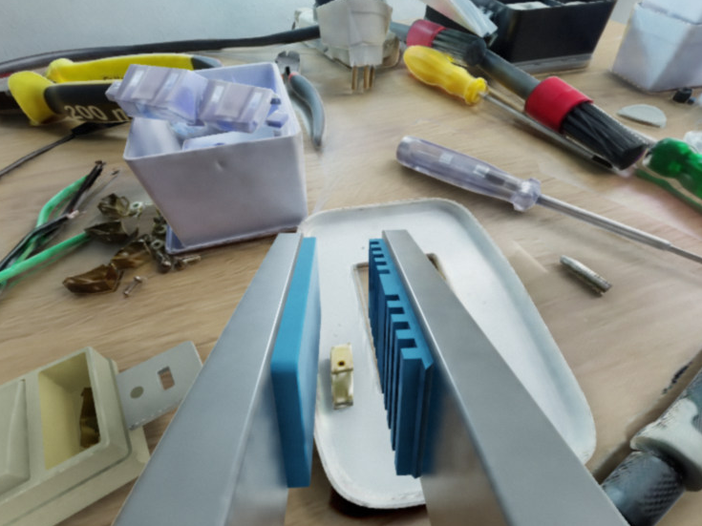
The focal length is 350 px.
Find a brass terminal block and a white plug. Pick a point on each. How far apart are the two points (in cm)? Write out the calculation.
Brass terminal block: pixel (343, 378), depth ≈ 11.7 cm
White plug: pixel (355, 30), depth ≈ 25.5 cm
Gap in the image plane ≈ 21.9 cm
Depth gap = 25.5 − 11.7 = 13.8 cm
Total distance = √(gap in the image plane² + depth gap²) = √(21.9² + 13.8²) = 25.9 cm
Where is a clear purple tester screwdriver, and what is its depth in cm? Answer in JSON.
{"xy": [442, 167], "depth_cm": 19.0}
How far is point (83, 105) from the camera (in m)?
0.220
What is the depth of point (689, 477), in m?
0.094
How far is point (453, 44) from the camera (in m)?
0.278
